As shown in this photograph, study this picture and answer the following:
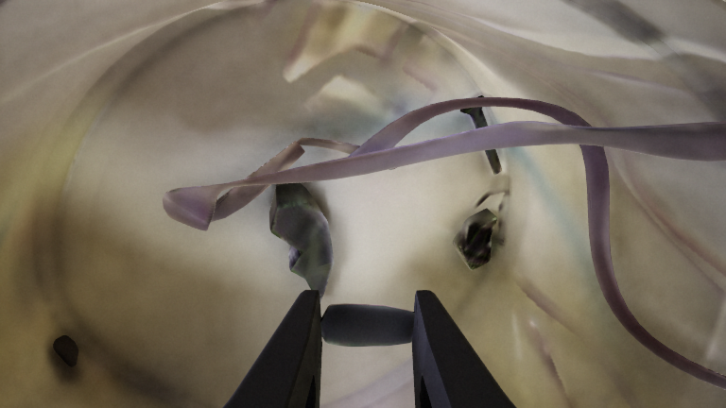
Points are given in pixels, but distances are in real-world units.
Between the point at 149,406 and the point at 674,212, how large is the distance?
5.32 inches

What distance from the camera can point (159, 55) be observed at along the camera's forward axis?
0.346 ft

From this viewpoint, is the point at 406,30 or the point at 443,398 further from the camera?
the point at 406,30

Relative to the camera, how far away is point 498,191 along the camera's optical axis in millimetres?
146

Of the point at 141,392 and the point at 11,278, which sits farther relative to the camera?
the point at 141,392

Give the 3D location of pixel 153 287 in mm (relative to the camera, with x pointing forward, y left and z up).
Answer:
(128, 54, -22)

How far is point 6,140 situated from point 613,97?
9.5 centimetres

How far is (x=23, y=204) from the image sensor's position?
10.0 cm

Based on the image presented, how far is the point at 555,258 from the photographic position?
136 mm

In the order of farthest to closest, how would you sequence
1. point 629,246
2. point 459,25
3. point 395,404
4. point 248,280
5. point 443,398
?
point 395,404, point 248,280, point 629,246, point 459,25, point 443,398

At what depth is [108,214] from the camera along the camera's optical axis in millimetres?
117

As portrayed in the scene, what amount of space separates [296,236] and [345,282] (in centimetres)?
2.7

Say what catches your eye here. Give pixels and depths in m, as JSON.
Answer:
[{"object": "purple ribbon", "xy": [201, 212], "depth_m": 0.091}, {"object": "dark jagged fragment", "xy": [289, 212], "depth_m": 0.123}, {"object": "small dark angular chunk", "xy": [479, 251], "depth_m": 0.144}]

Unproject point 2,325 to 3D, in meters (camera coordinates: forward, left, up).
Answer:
(0.101, 0.073, -0.025)

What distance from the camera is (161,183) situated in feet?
0.39

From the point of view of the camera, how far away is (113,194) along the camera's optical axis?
0.12m

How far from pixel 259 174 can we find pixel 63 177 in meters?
0.04

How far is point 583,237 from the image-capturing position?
125mm
